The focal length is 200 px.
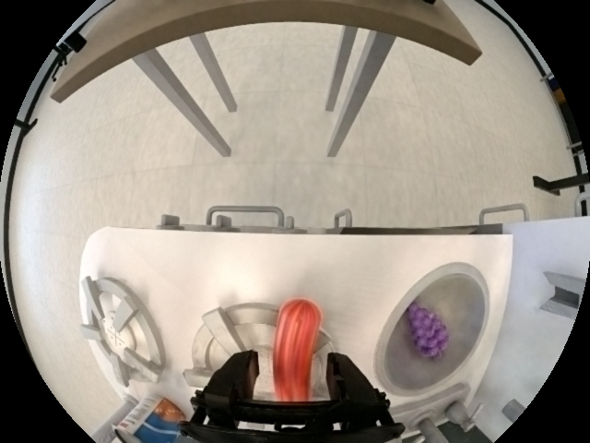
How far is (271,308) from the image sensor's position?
14.4 cm

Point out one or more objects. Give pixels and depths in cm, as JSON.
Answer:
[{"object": "purple toy grapes", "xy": [431, 343], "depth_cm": 16.4}, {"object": "grey handle", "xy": [515, 207], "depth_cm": 17.6}, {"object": "toy hot dog", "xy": [295, 374], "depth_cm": 10.2}]

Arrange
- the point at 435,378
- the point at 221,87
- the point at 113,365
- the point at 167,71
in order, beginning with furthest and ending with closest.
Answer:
1. the point at 221,87
2. the point at 167,71
3. the point at 435,378
4. the point at 113,365

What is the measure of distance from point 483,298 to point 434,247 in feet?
0.361

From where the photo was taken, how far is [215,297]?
154mm

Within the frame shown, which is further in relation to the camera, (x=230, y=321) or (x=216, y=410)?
(x=230, y=321)

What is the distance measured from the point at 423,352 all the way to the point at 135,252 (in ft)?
1.078

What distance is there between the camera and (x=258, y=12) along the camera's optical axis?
0.248 feet

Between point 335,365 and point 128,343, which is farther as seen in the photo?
point 128,343

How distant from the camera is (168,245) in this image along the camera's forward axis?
0.157 metres

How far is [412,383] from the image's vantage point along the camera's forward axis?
0.513 ft

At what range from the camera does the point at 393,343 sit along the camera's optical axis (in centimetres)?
19.7

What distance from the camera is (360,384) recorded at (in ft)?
0.247

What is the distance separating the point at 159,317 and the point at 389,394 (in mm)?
249

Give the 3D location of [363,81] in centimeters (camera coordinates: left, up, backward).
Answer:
(-11.9, 24.1, -28.3)

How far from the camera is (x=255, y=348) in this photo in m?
0.143

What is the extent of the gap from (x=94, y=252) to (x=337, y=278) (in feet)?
0.882

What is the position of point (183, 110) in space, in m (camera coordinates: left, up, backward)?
(0.244, 0.244, -0.359)
